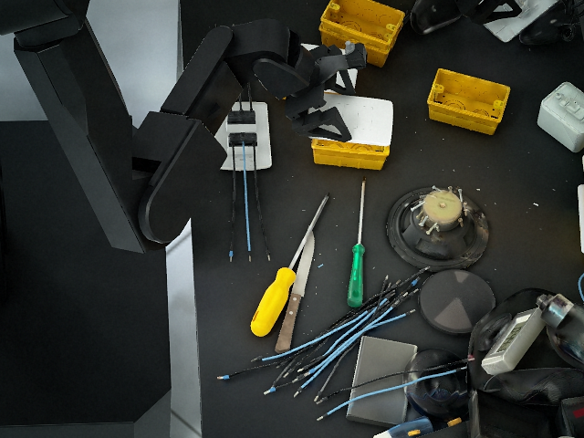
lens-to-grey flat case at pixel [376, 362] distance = 2.75 metres.
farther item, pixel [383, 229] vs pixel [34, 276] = Pixel [34, 276].
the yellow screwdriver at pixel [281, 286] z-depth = 2.79 metres.
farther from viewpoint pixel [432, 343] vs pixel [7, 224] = Pixel [7, 224].
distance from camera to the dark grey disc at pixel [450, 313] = 2.80 metres.
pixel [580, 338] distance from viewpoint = 2.72 metres.
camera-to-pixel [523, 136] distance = 3.00 metres.
